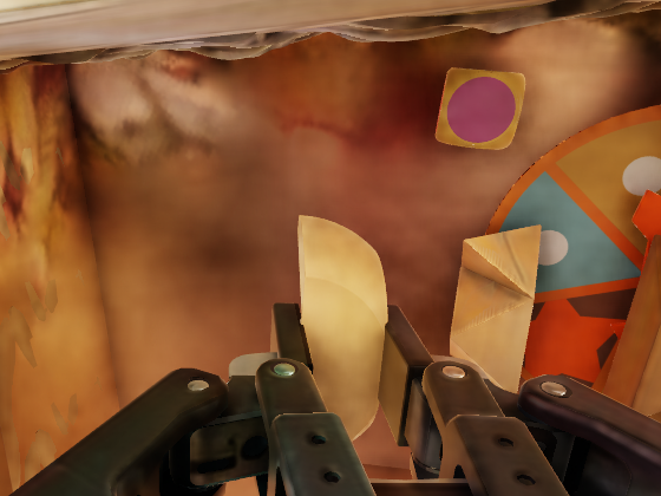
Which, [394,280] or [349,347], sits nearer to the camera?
[349,347]

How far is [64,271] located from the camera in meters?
0.200

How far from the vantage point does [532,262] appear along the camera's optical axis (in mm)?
180

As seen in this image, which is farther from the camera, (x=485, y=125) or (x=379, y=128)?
(x=379, y=128)

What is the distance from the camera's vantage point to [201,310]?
219mm

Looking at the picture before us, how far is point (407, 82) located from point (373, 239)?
0.163 ft

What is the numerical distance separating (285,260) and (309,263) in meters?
0.059

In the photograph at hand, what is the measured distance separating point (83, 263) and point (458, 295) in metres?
0.133

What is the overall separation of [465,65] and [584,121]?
36 mm

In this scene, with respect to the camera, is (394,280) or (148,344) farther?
(148,344)

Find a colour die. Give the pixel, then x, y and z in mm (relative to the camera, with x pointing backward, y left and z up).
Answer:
[466,98], at (-166, -35, 39)

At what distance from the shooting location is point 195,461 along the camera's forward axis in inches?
4.43

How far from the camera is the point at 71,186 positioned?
0.670ft

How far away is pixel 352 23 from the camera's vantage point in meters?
0.124

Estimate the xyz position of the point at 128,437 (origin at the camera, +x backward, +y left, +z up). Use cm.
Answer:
(-9.6, 3.4, -3.2)

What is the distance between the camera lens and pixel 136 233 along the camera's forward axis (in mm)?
214

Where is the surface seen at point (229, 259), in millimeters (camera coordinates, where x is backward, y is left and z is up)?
(-211, 37, -4)

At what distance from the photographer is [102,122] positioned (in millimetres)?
204
